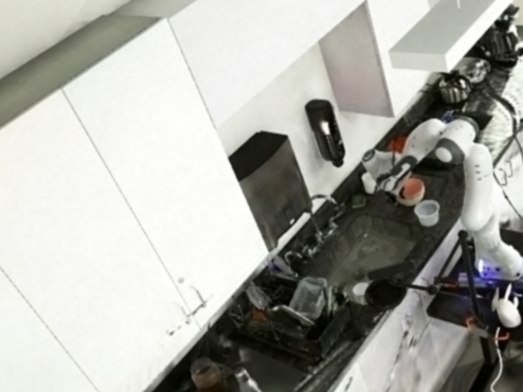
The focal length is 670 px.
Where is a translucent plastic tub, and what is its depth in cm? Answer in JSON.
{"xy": [425, 208], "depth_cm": 319.7}
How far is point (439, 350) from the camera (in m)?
3.349
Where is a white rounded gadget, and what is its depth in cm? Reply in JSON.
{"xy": [507, 316], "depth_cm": 268.6}
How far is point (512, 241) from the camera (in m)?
3.101
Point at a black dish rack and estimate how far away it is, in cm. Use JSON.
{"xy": [263, 334], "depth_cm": 287.4}
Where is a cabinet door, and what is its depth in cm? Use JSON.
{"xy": [392, 381], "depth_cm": 300.6}
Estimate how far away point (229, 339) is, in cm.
293.0
